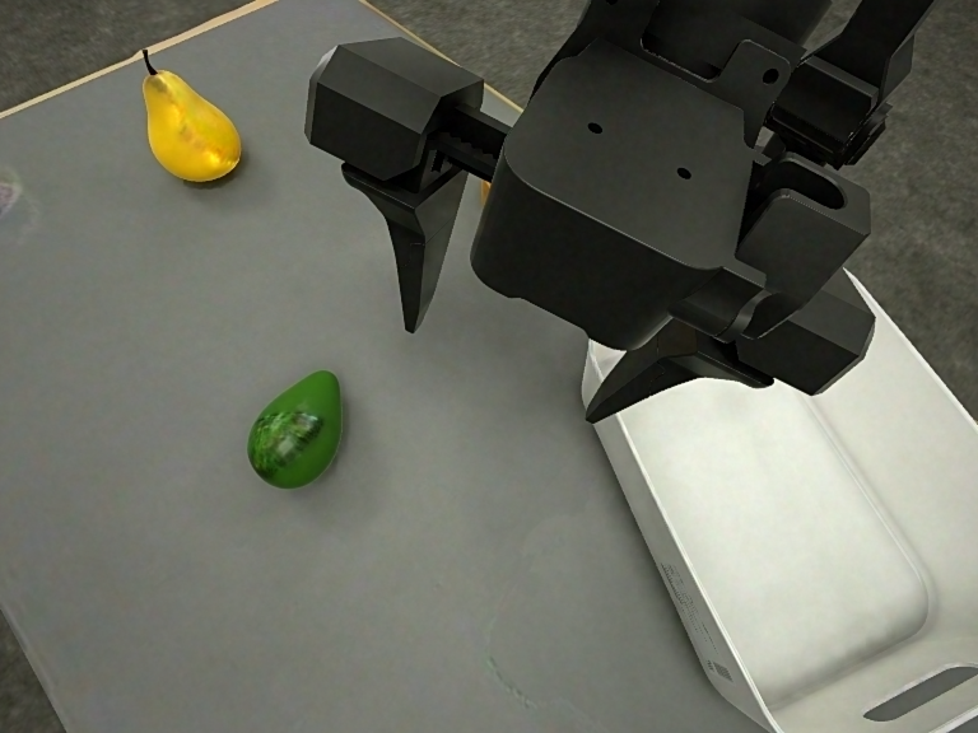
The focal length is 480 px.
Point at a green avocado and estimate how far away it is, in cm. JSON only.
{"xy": [301, 412], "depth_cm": 32.6}
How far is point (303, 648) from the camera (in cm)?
31.5
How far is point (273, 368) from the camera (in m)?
0.401
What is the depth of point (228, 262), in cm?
44.6
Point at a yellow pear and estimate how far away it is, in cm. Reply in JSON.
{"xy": [178, 118], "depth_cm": 42.7}
